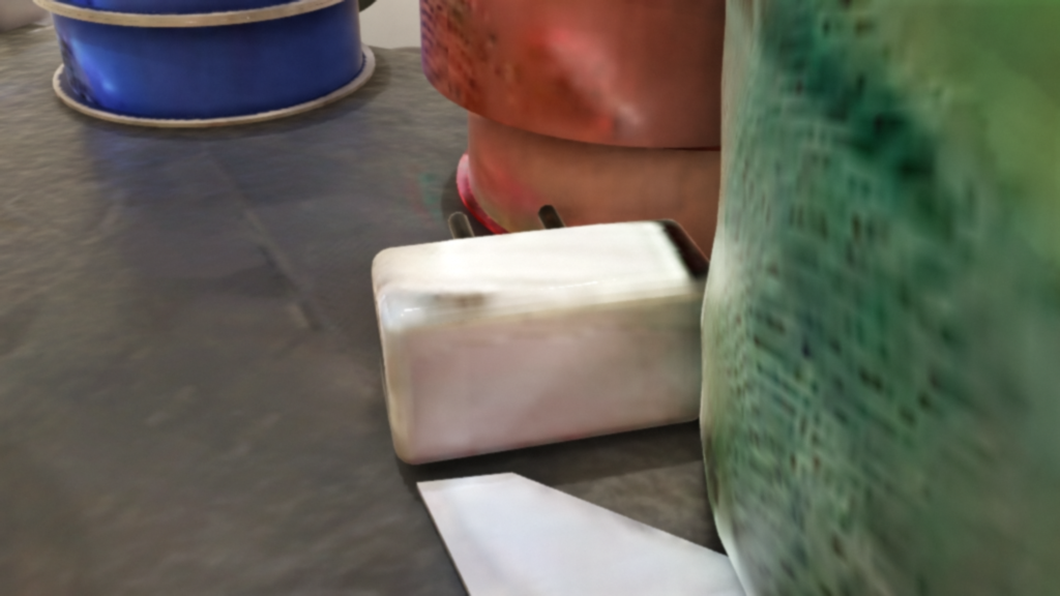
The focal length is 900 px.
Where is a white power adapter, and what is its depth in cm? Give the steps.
Pixel: (487, 347)
Edges: (532, 231), (564, 440)
Apparent size = sqrt((564 - 532)^2 + (440 - 231)^2) = 211 px
True size ≈ 3.3 cm
Depth = focal length * true size / apparent size = 900 * 3.3 / 211 = 14.1 cm
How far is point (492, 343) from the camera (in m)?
0.129
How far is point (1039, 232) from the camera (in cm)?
5.8
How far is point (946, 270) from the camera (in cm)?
6.6
